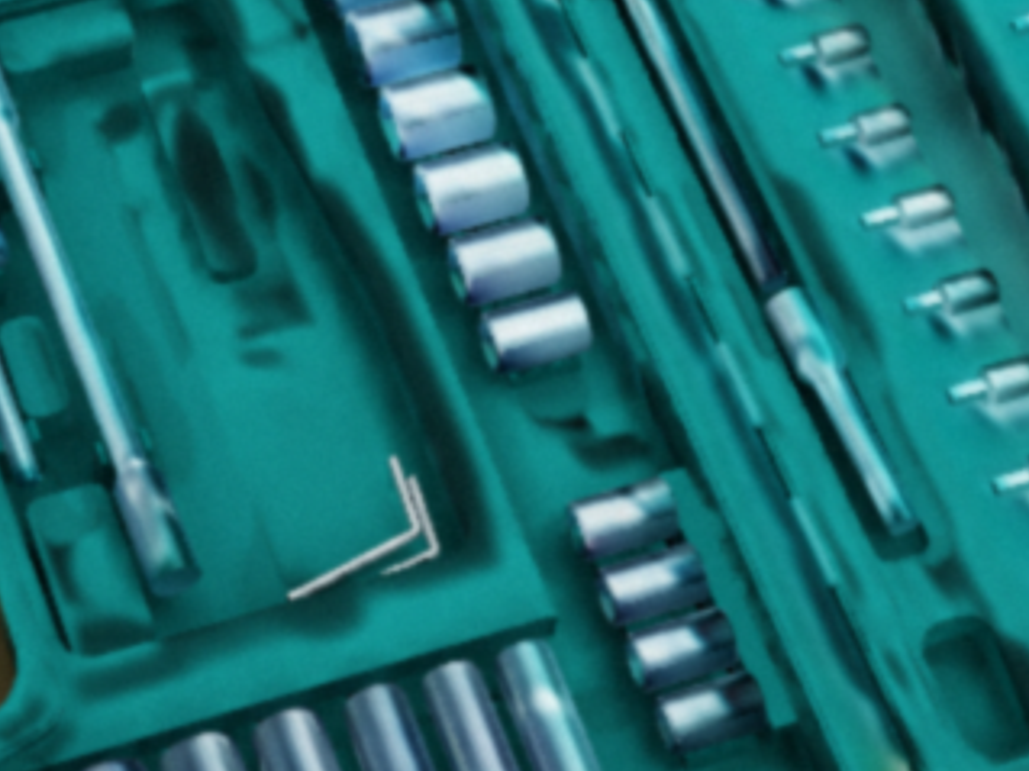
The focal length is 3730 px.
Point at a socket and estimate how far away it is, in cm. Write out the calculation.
Location: (714, 701)
Opposite edges: (658, 728), (763, 697)
Size in the image = √((763 - 658)² + (728 - 697)²) = 109 px
Physical size ≈ 2.2 cm
Depth = focal length × physical size / size in the image = 3730 × 2.2 / 109 = 75.3 cm
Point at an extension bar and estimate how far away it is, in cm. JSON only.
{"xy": [137, 495], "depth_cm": 74.4}
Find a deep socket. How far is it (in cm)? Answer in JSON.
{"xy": [479, 756], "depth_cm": 71.4}
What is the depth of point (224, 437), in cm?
77.4
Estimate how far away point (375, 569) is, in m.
0.758
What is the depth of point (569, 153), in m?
0.799
